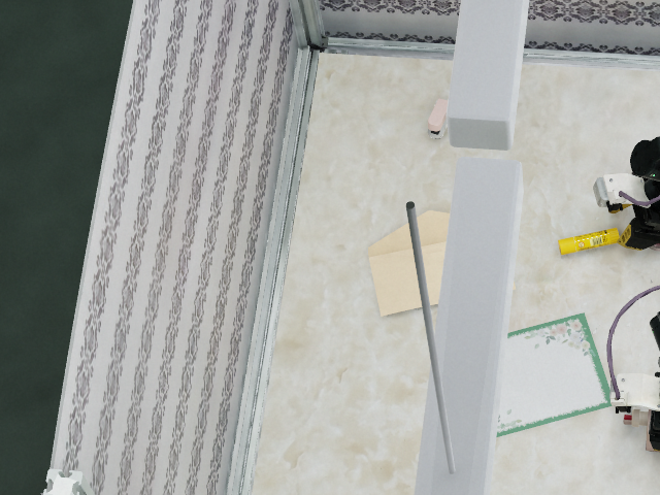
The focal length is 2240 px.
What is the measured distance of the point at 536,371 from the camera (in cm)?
350.3

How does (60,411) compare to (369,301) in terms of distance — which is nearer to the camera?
(60,411)

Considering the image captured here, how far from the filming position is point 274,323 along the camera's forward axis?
3.609 meters

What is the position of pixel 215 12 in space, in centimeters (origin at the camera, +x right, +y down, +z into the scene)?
(-16.5, -33.7, 321.6)

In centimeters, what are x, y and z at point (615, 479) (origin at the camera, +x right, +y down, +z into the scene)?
(43.4, 35.3, 340.8)

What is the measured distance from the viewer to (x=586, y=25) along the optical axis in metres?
3.756

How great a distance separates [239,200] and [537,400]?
0.558m

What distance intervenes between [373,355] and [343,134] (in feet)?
1.347

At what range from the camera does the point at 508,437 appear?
345.8cm

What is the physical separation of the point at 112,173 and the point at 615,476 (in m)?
1.089

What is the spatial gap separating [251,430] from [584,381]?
20.93 inches

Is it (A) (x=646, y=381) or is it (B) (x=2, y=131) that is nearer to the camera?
(A) (x=646, y=381)

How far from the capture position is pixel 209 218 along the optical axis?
327.7cm

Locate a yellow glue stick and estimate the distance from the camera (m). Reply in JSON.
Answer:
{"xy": [608, 237], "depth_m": 3.572}

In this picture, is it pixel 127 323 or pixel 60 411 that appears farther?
pixel 127 323

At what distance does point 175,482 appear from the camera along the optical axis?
315.4cm

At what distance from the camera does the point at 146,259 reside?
114.19 inches

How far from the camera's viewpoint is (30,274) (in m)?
4.573
